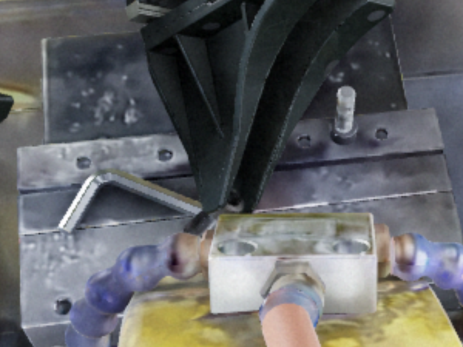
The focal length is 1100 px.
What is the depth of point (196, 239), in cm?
35.3
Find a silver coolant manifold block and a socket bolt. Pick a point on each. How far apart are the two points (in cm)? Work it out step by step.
Silver coolant manifold block: pixel (306, 238), depth ~ 34.3 cm
Socket bolt: pixel (346, 128), depth ~ 62.8 cm
Difference across the image ~ 5.5 cm
Depth difference = 62.8 - 34.3 = 28.5 cm
Total distance = sqrt(difference across the image**2 + depth difference**2) = sqrt(5.5**2 + 28.5**2) = 29.0 cm
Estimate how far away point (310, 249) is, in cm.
33.5
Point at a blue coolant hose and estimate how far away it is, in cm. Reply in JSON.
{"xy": [451, 262], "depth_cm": 35.6}
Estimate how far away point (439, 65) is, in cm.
100.3
